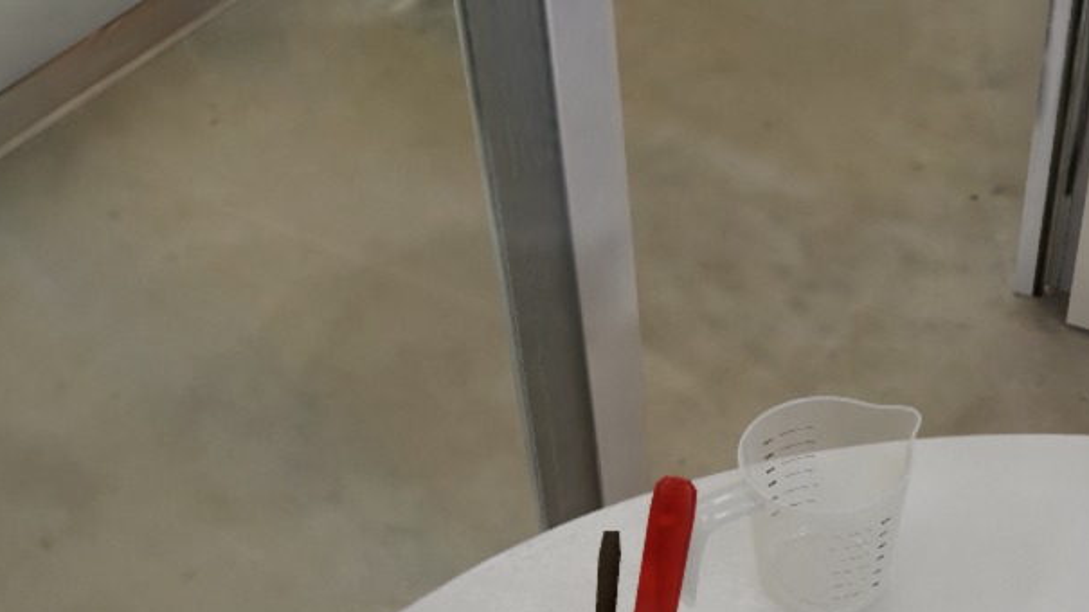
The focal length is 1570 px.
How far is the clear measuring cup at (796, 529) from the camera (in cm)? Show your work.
Physical span ≈ 10.7 cm
Opposite edges: (783, 608), (820, 396)
Span in the image = √((820 − 783)² + (608 − 396)²) = 215 px
Distance = focal length × physical span ÷ span in the image = 1570 × 10.7 ÷ 215 = 78.1 cm
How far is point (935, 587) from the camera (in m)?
0.791
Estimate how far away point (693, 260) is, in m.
2.214
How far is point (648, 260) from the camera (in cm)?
222.9
